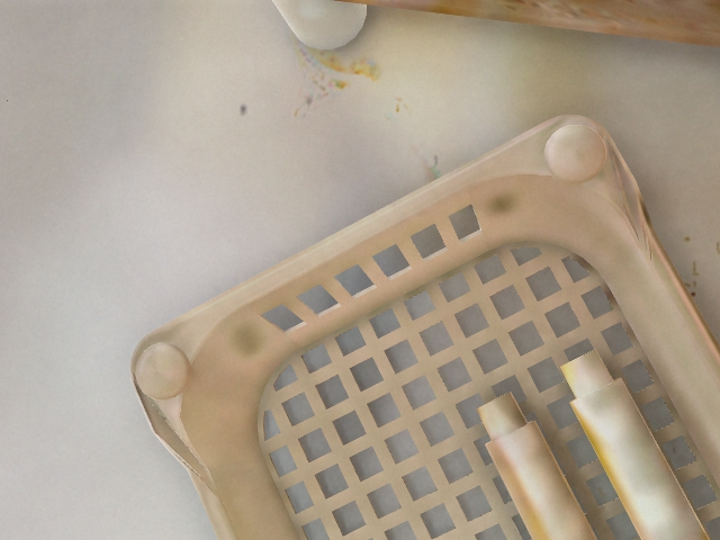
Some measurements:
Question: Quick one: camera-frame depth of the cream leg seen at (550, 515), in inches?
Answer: Its depth is about 10.7 inches.

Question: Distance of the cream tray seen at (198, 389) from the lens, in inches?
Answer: The depth is 11.4 inches.

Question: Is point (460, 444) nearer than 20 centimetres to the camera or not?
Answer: No.

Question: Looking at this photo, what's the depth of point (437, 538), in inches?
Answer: It's 11.7 inches away.

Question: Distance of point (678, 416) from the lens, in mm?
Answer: I'd say 286 millimetres.

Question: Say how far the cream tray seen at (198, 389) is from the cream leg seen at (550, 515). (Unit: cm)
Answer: That's roughly 12.4 centimetres.

